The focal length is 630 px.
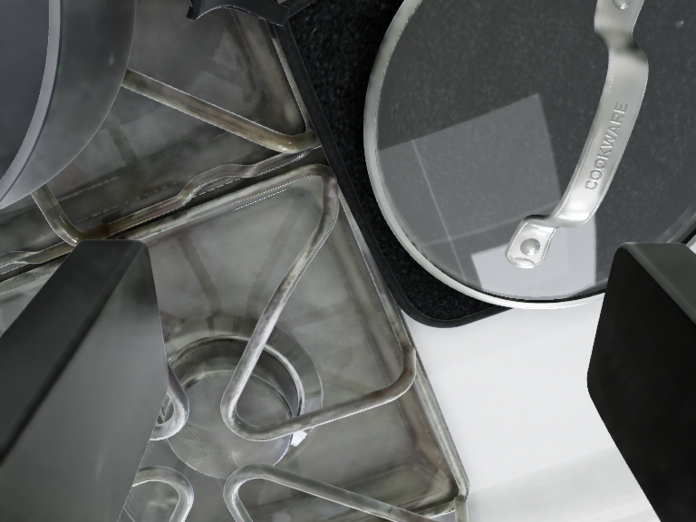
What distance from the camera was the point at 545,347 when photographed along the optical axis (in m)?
0.327

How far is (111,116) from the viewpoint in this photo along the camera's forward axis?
29.1 centimetres

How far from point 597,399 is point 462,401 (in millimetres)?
269

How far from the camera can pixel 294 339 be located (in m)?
0.340

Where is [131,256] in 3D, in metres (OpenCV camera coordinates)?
(-0.023, -0.001, 0.066)

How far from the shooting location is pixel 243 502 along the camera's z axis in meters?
0.382

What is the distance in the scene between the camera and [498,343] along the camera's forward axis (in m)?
0.325

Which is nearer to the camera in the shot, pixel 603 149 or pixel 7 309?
pixel 603 149

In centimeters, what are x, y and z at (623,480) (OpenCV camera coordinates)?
(15.3, 12.3, 35.2)

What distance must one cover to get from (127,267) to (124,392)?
13mm

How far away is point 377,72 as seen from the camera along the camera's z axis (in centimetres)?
24.7

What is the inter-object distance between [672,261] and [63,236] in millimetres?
242

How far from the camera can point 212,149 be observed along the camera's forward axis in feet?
0.955

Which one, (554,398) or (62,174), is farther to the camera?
(554,398)

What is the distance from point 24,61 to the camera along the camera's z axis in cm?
22.5

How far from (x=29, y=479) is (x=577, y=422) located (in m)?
0.344

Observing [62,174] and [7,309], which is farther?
[7,309]
